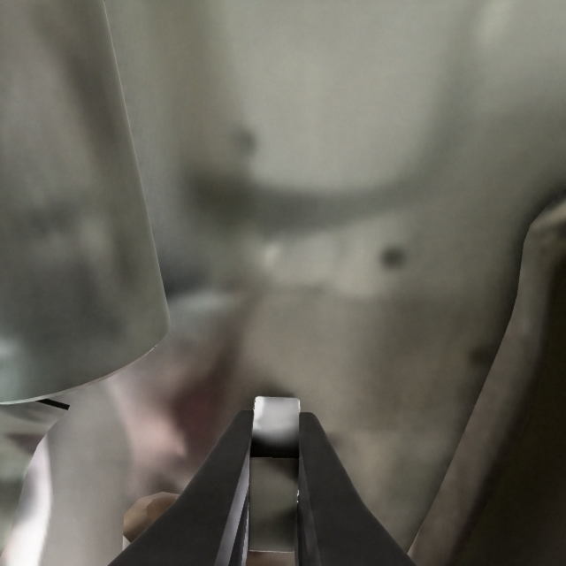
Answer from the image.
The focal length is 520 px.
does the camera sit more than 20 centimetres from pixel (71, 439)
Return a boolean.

False

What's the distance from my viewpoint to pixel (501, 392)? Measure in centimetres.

Approximately 9.4 centimetres.

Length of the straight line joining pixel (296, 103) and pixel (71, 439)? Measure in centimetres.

Approximately 9.1 centimetres.

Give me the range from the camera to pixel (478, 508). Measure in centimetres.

Approximately 9.2 centimetres.

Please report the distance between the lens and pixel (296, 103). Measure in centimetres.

Approximately 9.3 centimetres.

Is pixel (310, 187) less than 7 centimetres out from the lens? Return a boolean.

False

